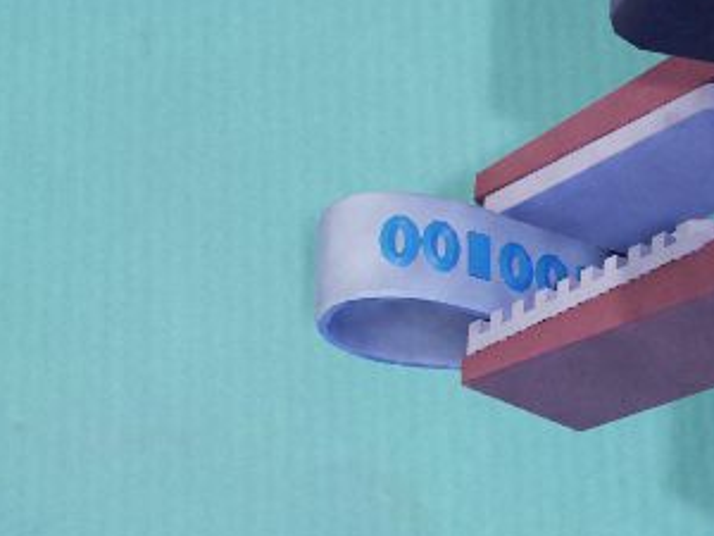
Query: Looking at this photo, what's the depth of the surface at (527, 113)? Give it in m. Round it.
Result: 0.54 m
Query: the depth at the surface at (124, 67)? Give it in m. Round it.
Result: 0.54 m
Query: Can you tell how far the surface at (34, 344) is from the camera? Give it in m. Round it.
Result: 0.52 m
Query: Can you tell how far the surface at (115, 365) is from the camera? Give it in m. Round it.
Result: 0.52 m
